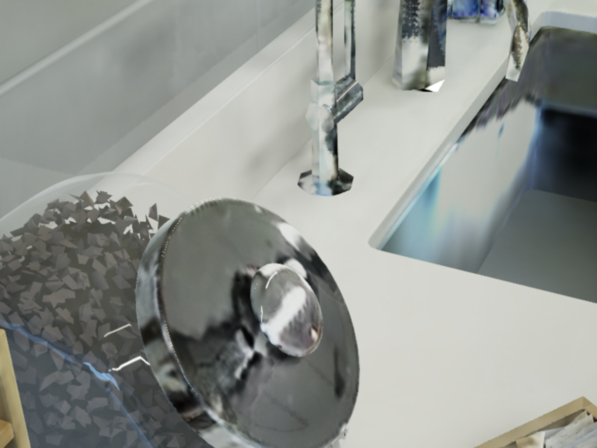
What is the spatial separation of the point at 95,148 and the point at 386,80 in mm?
446

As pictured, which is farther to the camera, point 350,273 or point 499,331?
point 350,273

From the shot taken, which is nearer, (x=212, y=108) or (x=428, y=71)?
(x=212, y=108)

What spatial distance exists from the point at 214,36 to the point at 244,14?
0.156 feet

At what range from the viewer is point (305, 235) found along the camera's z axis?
87.0 cm

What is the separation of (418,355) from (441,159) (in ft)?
0.996

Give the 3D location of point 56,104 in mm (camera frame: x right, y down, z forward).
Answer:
(-147, -72, 679)

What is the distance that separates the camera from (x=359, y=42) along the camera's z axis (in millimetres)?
1062

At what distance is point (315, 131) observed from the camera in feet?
2.972

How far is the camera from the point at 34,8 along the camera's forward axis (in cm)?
63.9

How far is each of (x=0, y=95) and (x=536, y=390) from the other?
37.5 cm

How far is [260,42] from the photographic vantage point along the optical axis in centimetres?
91.6

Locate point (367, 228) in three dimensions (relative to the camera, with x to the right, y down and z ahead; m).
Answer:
(0.054, 0.003, 0.877)

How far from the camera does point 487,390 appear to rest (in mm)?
714

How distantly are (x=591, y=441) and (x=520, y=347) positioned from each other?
169 mm

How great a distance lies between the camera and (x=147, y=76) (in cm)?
76.7

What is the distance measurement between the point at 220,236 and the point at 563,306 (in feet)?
1.157

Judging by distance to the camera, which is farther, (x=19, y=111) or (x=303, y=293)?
(x=19, y=111)

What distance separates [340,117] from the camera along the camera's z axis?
35.45 inches

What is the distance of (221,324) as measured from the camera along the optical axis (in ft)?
1.620

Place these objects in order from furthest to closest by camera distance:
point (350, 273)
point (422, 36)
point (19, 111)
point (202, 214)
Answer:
point (422, 36) → point (350, 273) → point (19, 111) → point (202, 214)

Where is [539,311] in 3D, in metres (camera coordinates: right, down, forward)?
(0.169, 0.061, 0.783)

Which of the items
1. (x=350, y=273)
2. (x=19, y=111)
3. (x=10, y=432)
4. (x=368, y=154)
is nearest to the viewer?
(x=10, y=432)
